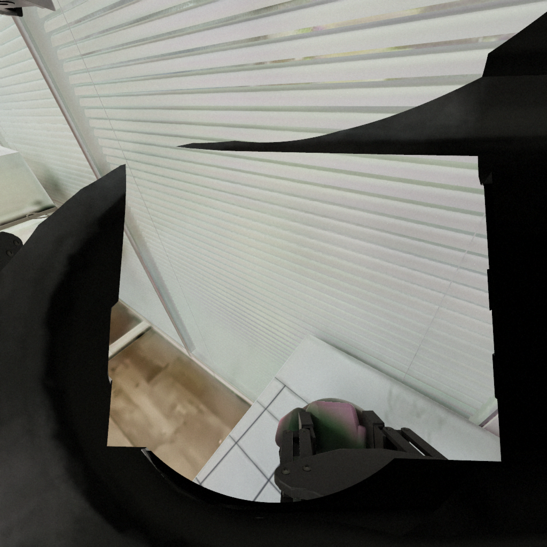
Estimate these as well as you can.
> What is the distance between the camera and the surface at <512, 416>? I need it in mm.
12 mm
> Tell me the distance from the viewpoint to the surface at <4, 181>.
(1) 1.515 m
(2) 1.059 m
2
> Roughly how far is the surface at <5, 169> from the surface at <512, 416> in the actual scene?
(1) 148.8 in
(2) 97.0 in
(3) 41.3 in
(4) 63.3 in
4
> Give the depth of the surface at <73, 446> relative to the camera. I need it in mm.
14 mm
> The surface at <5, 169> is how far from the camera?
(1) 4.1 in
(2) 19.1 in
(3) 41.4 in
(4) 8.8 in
3
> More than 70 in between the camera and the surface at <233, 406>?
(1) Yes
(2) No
2
